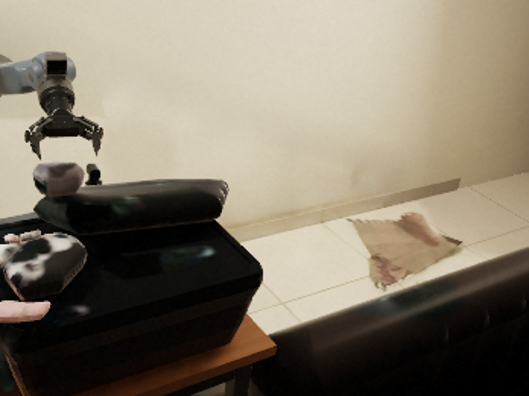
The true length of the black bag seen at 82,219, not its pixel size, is 276 mm.
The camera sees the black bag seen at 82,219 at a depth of 909 mm.
